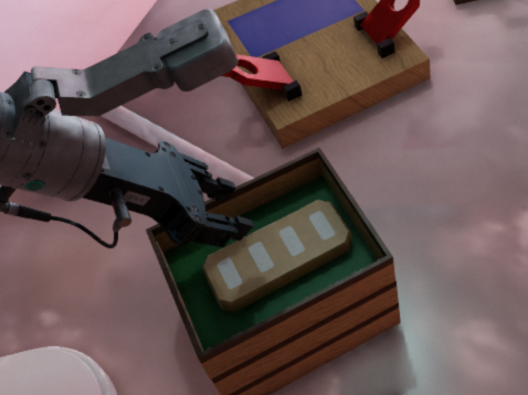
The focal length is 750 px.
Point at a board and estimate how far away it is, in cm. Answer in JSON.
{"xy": [338, 56], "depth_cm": 90.3}
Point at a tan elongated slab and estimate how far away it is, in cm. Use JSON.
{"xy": [266, 269], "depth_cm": 64.4}
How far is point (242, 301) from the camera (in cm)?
63.1
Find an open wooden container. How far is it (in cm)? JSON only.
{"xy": [329, 324], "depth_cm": 63.9}
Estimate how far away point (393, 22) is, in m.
0.89
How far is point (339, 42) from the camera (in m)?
0.92
